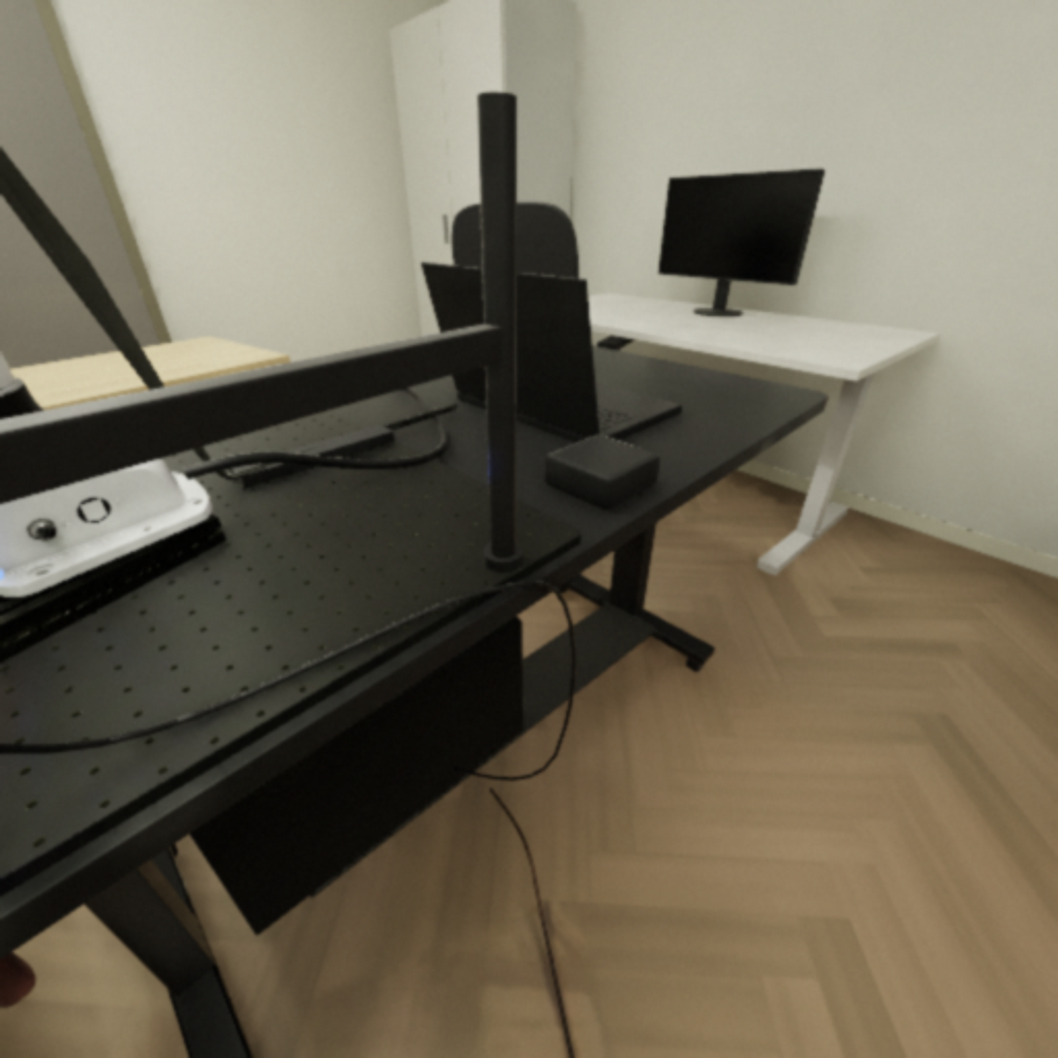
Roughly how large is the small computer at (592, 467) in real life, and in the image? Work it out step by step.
Actual span: about 13.4 cm
Edges: (550, 452), (646, 487)
Apparent span = sqrt((646 - 550)^2 + (487 - 452)^2) = 102 px
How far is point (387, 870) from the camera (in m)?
0.978
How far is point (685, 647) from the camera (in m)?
1.361
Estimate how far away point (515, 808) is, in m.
1.080
